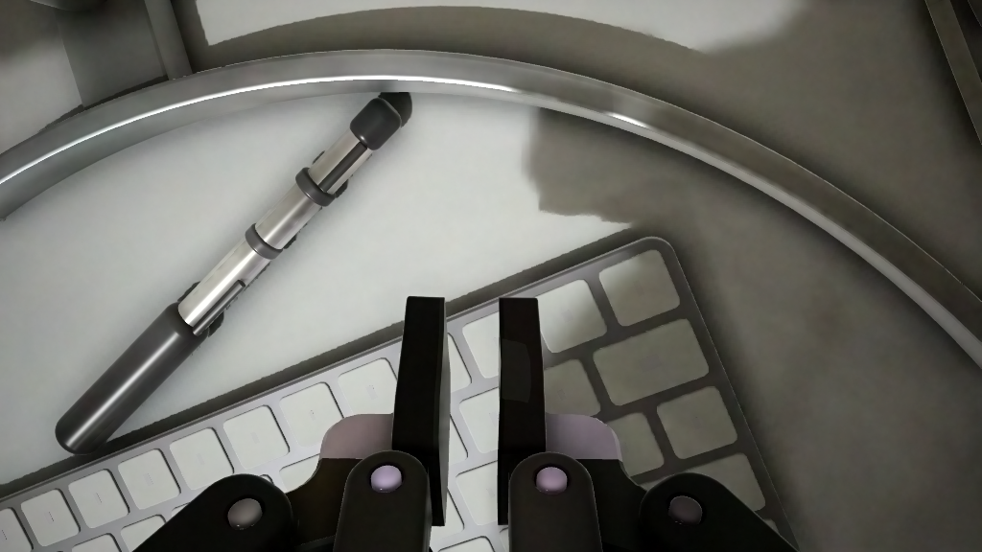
Q: do i go right to grab the spot at pixel (698, 418)?
A: yep
Q: How far must the fingertips go to be at the spot at pixel (157, 57)? A rough figure will do.
A: The gap is 12 cm.
Q: how far do the fingers have to go forward to get to the spot at pixel (466, 167)
A rough figure will do.
A: 6 cm forward.
